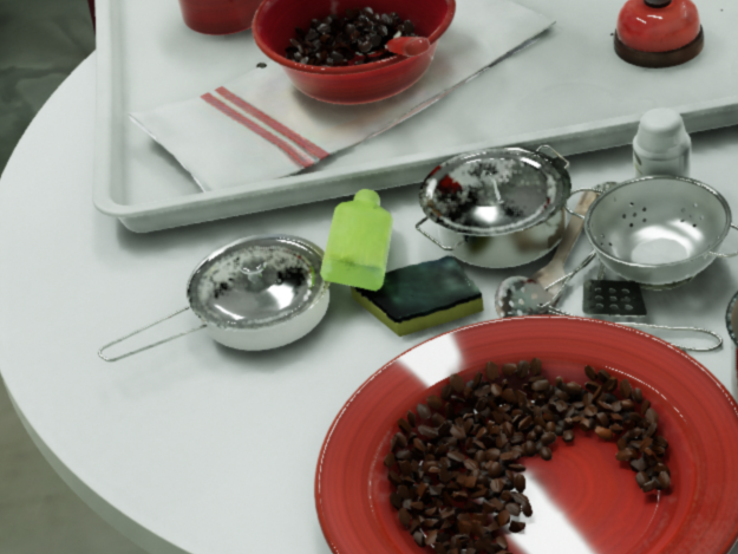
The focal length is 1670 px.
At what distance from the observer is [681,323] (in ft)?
3.58

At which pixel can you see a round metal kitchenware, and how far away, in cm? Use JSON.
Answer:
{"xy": [228, 284], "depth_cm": 112.8}

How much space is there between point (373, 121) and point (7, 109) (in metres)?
1.60

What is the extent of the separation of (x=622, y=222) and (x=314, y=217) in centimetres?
22.9

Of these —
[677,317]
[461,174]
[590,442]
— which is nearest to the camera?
[590,442]

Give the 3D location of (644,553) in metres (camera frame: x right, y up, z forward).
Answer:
(0.155, -0.156, 0.941)

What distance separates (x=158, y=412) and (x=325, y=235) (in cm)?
20.0

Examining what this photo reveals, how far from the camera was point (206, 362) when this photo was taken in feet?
3.68

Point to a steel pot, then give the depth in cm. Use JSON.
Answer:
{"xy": [552, 233], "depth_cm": 114.9}

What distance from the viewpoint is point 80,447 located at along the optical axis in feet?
3.53

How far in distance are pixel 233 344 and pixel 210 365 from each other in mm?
21

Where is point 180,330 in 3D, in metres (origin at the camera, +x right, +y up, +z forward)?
(-0.130, -0.037, 1.151)

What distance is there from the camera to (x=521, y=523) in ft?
3.17

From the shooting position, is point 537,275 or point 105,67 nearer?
point 537,275

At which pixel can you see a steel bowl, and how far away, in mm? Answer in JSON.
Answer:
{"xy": [655, 267], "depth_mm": 1080}

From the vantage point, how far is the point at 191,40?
1.44 m

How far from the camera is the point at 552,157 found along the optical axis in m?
1.18

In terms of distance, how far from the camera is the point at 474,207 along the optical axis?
3.772 ft

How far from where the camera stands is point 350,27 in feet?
4.49

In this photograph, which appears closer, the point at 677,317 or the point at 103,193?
the point at 677,317

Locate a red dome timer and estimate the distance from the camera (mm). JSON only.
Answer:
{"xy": [642, 44], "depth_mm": 1304}
